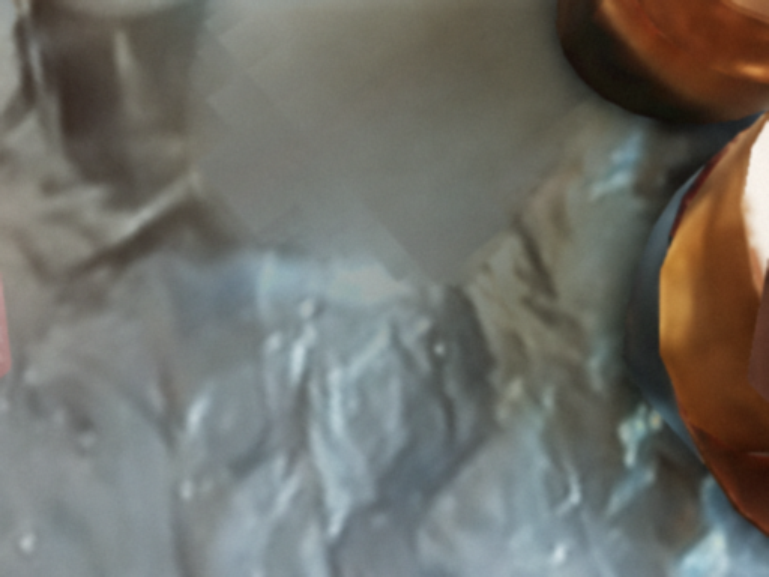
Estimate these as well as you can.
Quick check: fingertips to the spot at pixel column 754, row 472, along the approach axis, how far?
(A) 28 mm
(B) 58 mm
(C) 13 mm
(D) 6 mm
(A)
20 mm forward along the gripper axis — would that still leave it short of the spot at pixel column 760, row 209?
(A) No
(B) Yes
(B)
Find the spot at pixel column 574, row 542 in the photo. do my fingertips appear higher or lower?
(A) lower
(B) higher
(B)
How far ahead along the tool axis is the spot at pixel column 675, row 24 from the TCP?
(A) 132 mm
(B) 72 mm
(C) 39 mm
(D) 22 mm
(B)
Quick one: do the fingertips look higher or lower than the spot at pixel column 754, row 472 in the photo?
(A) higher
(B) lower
(A)
